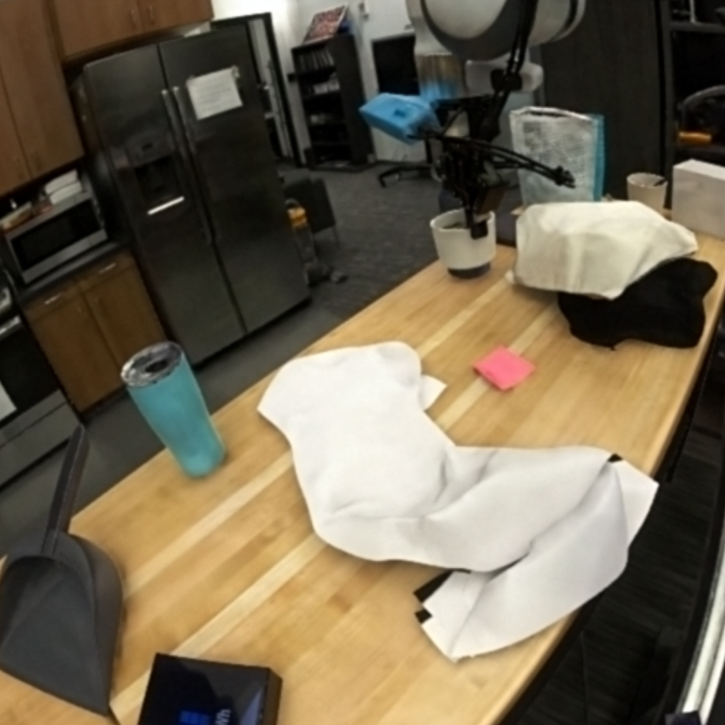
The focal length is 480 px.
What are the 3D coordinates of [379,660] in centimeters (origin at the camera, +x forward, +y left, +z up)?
(40.1, -1.1, -28.4)

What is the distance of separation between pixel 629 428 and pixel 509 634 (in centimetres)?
32.0

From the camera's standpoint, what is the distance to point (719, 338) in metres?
1.477

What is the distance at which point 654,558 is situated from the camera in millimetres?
1308

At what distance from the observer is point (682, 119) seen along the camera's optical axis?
1355 millimetres

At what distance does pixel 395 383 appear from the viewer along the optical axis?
0.698m

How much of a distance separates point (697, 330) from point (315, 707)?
2.416 feet

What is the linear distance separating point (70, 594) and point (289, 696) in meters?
0.335

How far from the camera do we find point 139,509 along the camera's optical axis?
61.8cm

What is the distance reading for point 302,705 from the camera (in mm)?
375

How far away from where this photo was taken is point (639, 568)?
4.258 ft

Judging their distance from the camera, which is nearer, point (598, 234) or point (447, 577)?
point (447, 577)

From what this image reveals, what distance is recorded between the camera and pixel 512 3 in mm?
256

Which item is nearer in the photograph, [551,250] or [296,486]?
[296,486]

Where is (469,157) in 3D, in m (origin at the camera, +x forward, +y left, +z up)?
(0.475, -0.112, 0.219)

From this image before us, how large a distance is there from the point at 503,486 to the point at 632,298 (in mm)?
452

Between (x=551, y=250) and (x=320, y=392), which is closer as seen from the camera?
(x=320, y=392)

